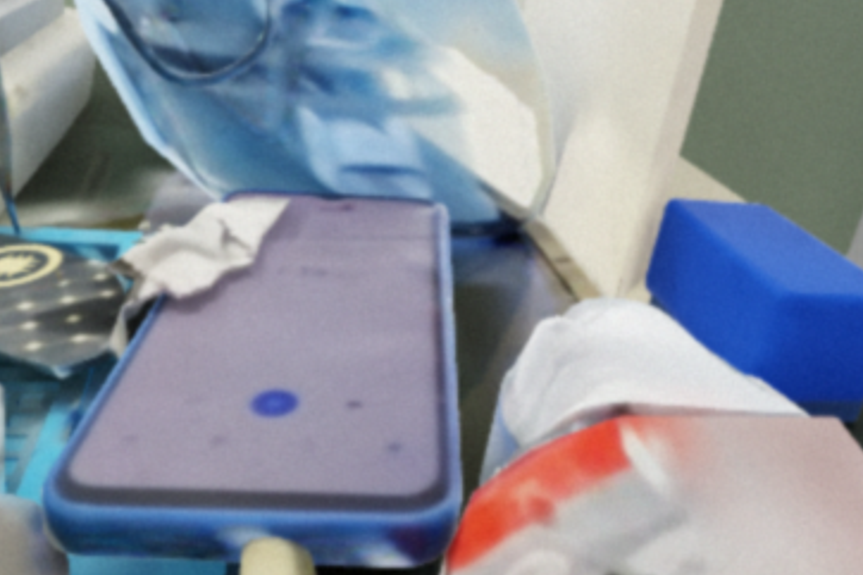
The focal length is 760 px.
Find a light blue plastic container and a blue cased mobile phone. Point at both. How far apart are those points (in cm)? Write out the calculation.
Light blue plastic container: at (263, 15), depth ≈ 27.5 cm
Blue cased mobile phone: at (301, 335), depth ≈ 19.5 cm
Offset in the image plane ≈ 10.5 cm
Depth offset = 27.5 - 19.5 = 8.0 cm
Distance = √(offset in the image plane² + depth offset²) = √(10.5² + 8.0²) = 13.2 cm
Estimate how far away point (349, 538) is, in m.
0.14
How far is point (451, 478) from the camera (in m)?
0.15
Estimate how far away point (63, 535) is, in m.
0.14
